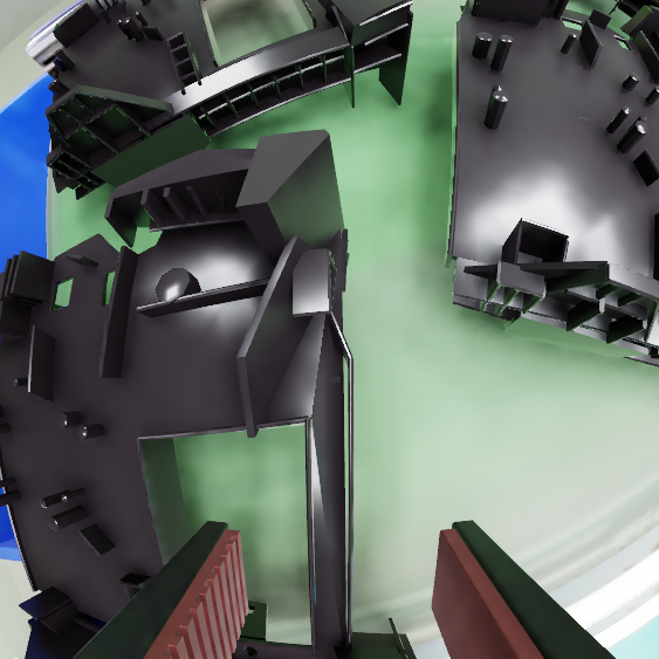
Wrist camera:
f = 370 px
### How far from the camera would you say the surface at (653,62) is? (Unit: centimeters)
8.8 centimeters.

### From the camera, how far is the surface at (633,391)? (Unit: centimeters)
12.6 centimeters.

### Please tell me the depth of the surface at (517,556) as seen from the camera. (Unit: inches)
4.8 inches.

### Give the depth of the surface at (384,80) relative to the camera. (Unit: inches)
6.0 inches.

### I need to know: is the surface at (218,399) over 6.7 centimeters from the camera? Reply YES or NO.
YES.

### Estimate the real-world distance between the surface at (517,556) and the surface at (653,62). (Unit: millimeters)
224 millimeters.

